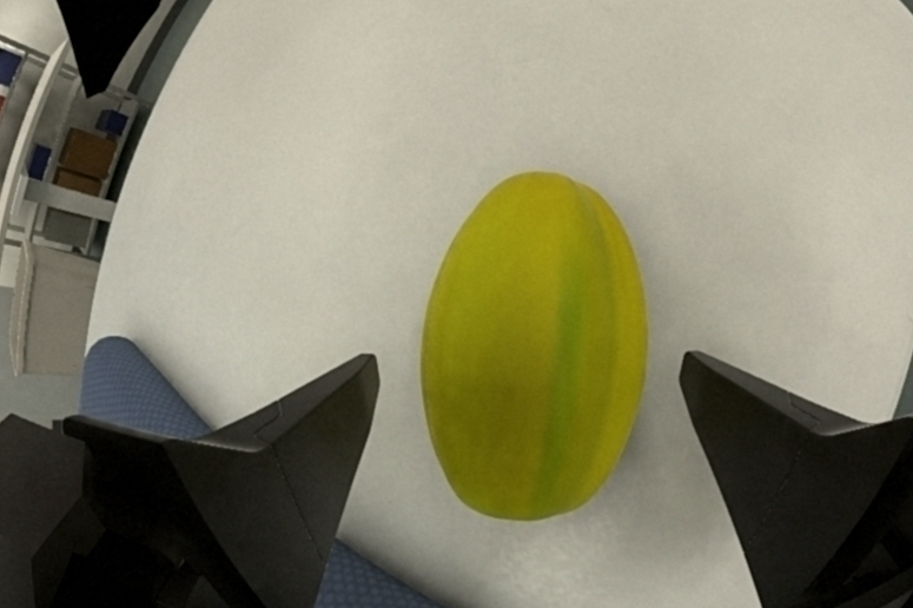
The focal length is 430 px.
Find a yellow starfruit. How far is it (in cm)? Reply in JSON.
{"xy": [566, 299], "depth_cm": 9.2}
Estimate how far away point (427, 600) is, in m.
0.149
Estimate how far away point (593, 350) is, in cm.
9.4
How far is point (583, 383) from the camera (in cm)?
9.2
